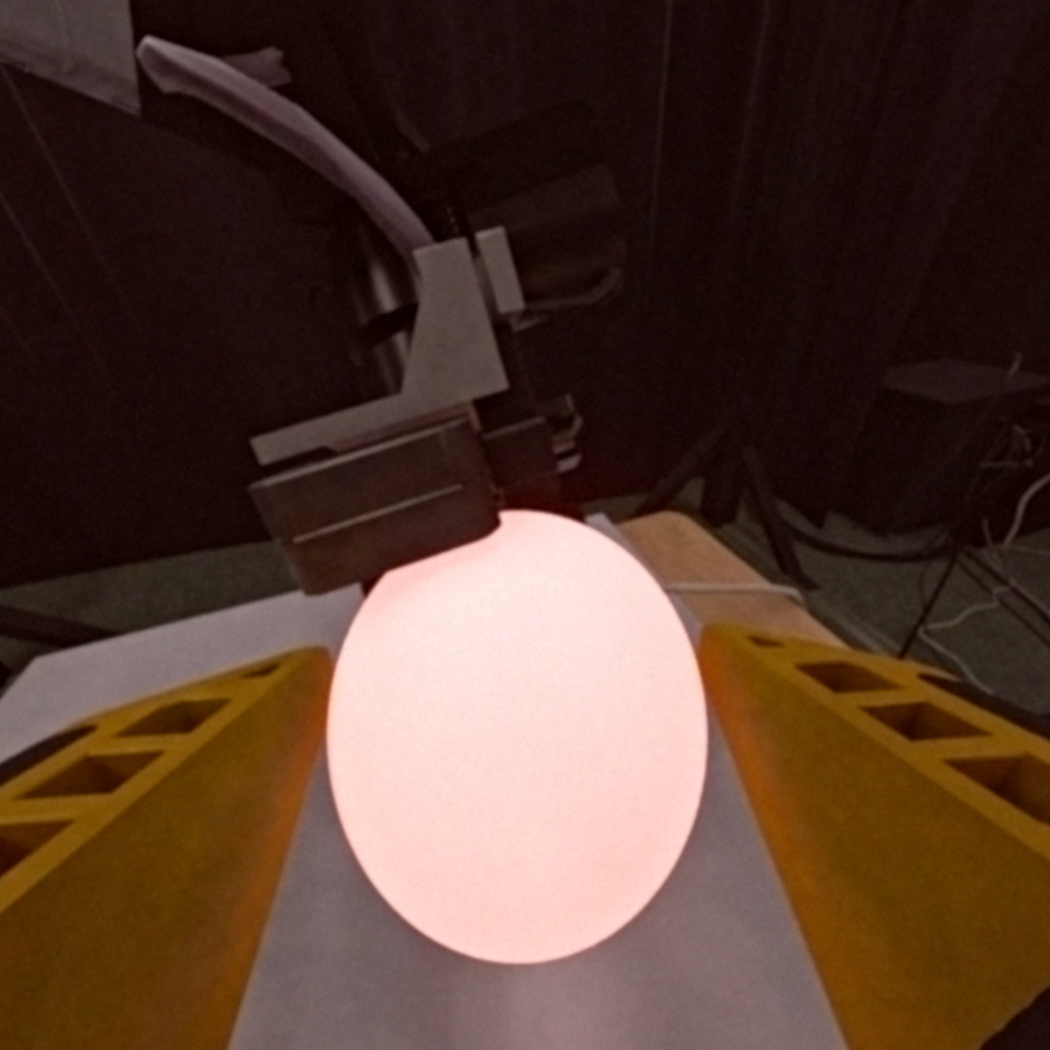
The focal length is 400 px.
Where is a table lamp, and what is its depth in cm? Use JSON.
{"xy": [460, 779], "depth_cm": 5.4}
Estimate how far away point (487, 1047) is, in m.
0.146
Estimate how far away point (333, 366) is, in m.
1.199
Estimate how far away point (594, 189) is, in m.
0.154
